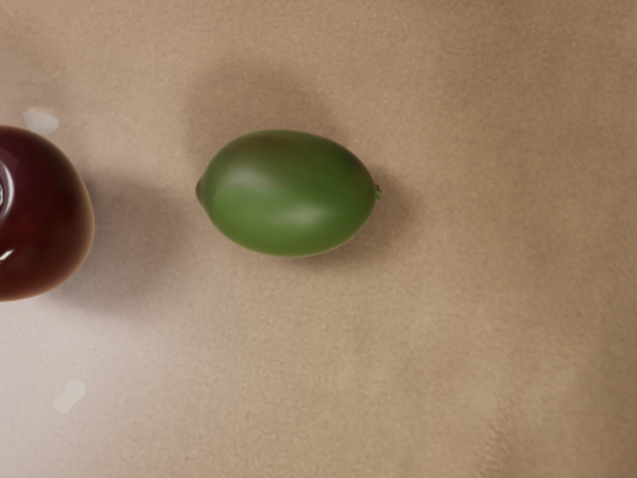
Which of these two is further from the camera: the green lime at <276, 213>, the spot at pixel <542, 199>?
The spot at pixel <542, 199>
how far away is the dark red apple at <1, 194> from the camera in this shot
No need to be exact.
0.28 m
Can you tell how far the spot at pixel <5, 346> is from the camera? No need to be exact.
0.34 m
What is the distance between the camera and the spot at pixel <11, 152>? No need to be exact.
0.28 m
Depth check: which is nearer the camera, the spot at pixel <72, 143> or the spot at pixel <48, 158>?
The spot at pixel <48, 158>
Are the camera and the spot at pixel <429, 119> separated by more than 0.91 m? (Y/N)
N
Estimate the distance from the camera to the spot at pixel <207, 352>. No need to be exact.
0.34 m
